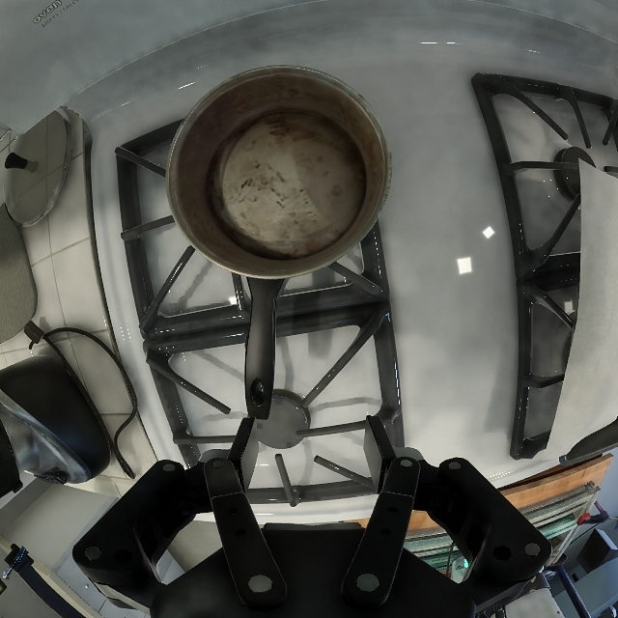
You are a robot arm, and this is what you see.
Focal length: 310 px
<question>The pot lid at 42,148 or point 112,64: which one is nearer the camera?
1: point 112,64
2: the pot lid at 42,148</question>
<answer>1</answer>
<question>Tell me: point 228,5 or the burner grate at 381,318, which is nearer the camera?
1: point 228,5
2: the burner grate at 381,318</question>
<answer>1</answer>
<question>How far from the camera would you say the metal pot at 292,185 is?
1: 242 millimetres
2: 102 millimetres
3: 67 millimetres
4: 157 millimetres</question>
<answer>1</answer>
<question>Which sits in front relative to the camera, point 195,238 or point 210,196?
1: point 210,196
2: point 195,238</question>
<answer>2</answer>
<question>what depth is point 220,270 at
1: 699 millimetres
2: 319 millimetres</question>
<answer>2</answer>
